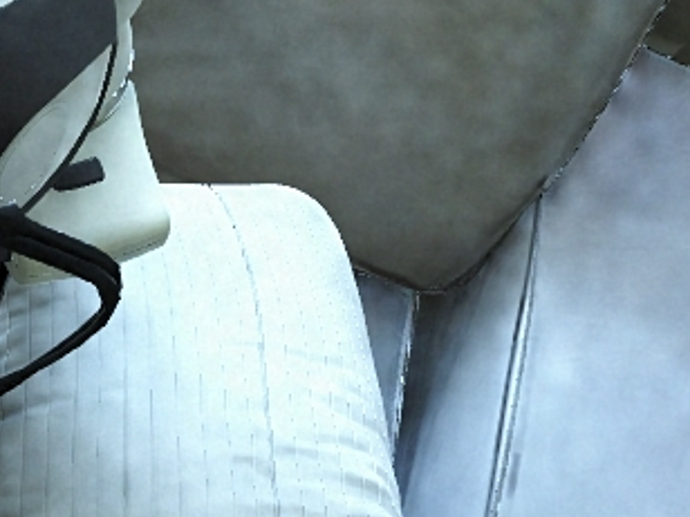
**what's the gap in depth from the spot at pixel <211, 327> to the spot at pixel <397, 370>
(Unit: cm)**
roughly 29.3 cm

**Relative to the camera, is the spot at pixel <384, 466> farther off than the spot at pixel <581, 43>? Return a boolean.**
false

**distance camera the spot at pixel <626, 437>
(Unit: cm)**
roughly 73.3 cm

**Say the depth of the spot at pixel <379, 332>. (Unit: cm)**
roughly 89.1 cm

**Taking depth into account, what's the distance between the spot at pixel <397, 370> and the spot at pixel <211, 327>? (Unit: cm)**
roughly 31.9 cm

**Need depth of the spot at pixel <574, 497> from the camera. (Unit: cm)**
roughly 68.8 cm

